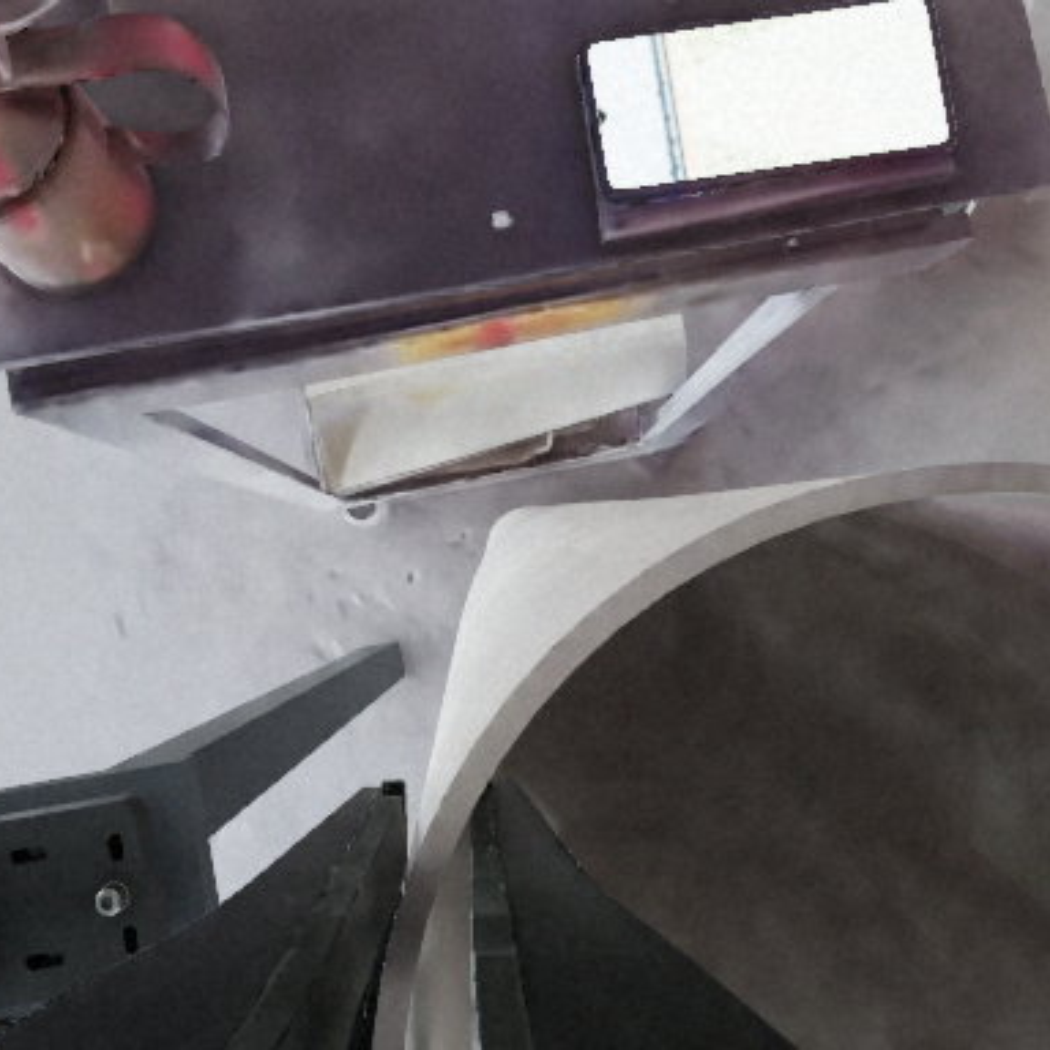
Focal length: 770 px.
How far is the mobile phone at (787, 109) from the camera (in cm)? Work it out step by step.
Real size ≈ 16.6 cm
Edges: (588, 143), (948, 83)
Size in the image = √((948 − 588)² + (143 − 83)²) = 365 px
Depth = focal length × real size ÷ size in the image = 770 × 16.6 ÷ 365 = 35.0 cm
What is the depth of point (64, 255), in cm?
31.9
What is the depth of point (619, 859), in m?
0.224
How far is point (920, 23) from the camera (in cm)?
35.0
